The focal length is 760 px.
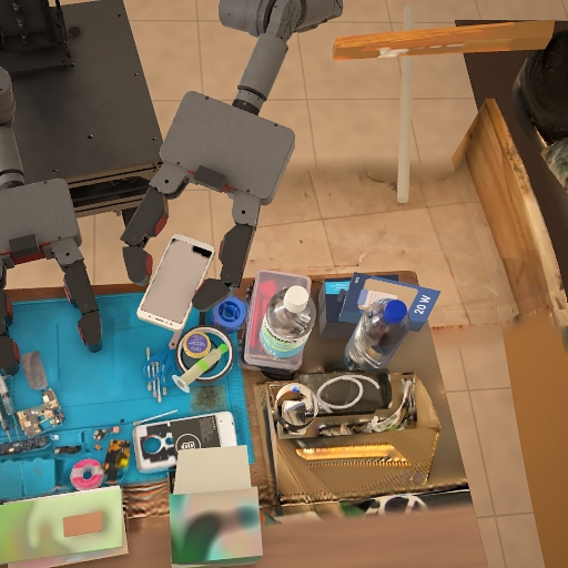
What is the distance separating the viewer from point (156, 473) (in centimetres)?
113.2

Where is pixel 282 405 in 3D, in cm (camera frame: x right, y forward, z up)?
(-0.3, 115.2, -18.4)

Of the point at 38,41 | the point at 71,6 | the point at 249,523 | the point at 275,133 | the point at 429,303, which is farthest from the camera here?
the point at 71,6

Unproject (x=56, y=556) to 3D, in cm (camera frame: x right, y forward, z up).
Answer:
(-31.2, 103.9, -37.3)

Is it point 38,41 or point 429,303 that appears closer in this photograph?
point 429,303

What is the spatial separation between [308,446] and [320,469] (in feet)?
0.164

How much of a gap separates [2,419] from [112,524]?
235 millimetres

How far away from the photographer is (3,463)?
1113 millimetres

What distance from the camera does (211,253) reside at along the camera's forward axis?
115.4cm

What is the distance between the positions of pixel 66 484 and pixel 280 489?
314 mm

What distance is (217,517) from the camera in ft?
3.303

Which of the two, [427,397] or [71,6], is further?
[71,6]

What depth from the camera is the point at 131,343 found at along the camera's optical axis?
1215mm

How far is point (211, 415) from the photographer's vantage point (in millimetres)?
1169

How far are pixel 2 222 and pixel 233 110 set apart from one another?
0.422 m

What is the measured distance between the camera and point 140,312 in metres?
1.099

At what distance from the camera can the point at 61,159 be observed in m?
1.738
